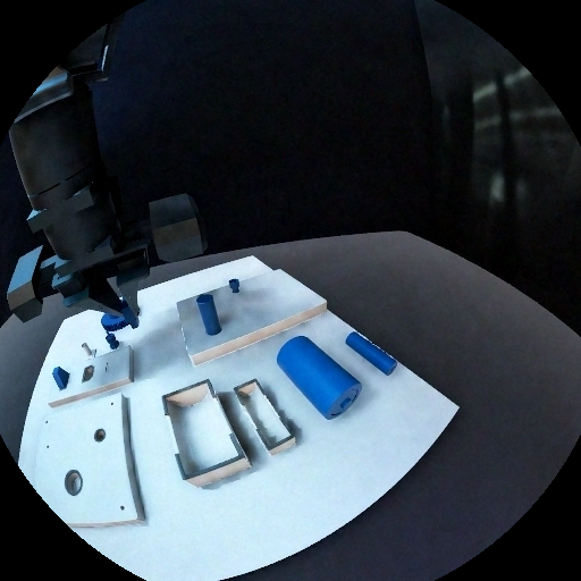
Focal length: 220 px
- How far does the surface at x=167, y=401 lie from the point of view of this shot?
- roughly 130 mm
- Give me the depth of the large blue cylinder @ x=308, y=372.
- roughly 137 mm
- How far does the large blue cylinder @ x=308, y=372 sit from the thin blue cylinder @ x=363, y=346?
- roughly 63 mm
